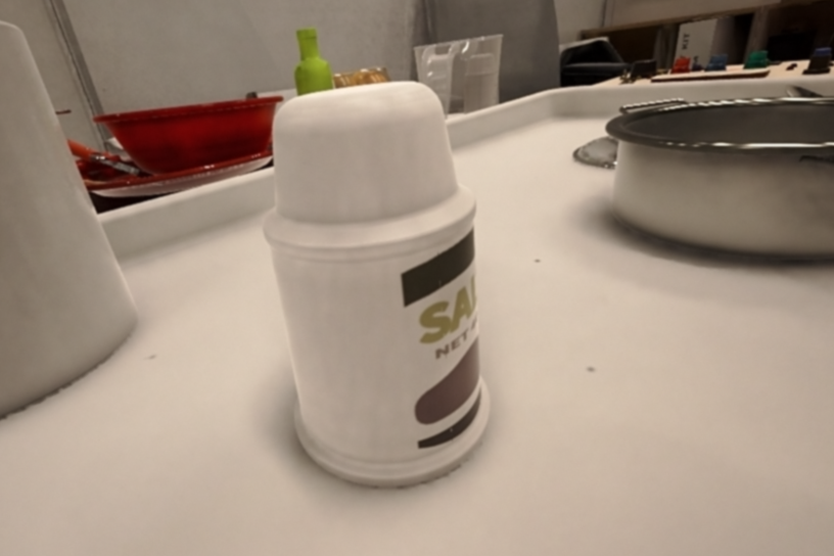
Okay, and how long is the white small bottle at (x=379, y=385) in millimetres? around 71 mm
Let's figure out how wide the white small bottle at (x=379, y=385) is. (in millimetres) around 36 mm
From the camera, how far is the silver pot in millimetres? around 131 mm
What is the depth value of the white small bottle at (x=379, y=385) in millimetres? around 75 mm
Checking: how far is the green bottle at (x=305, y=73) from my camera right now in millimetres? around 459 mm
